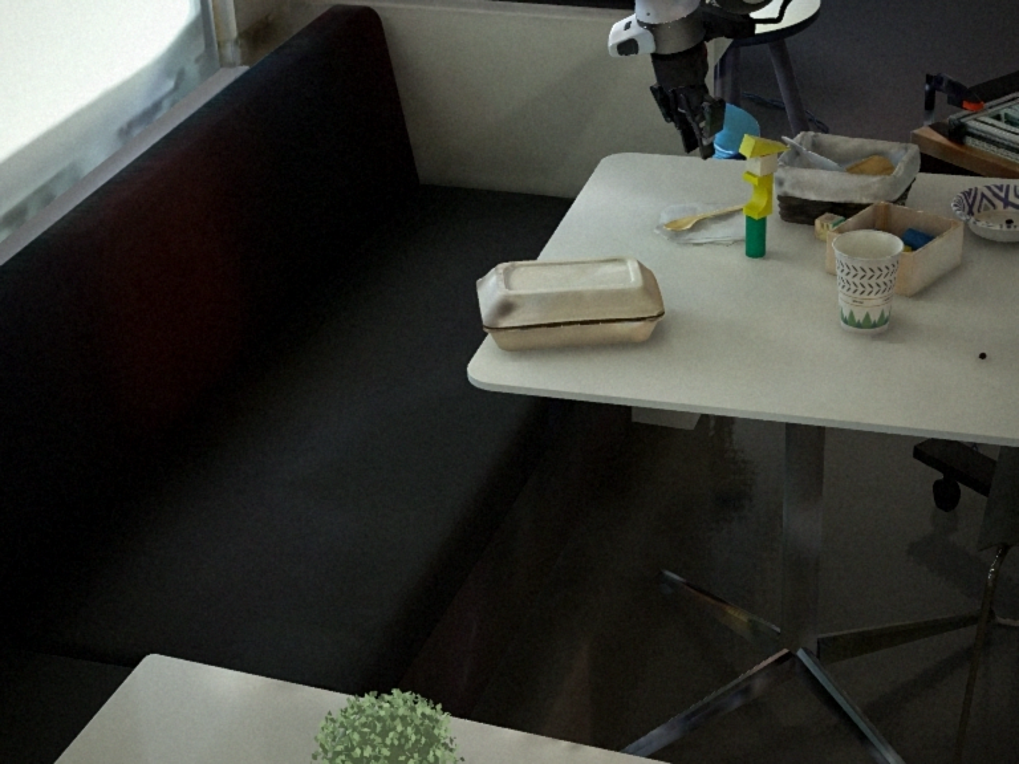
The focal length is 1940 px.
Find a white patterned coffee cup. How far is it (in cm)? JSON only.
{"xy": [859, 289], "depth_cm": 243.7}
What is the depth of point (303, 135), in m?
3.211
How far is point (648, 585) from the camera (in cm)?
327.3
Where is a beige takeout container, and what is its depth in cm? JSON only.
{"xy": [577, 291], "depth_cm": 244.6}
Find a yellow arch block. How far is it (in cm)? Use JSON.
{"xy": [763, 195], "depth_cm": 265.4}
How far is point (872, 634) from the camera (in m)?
2.971
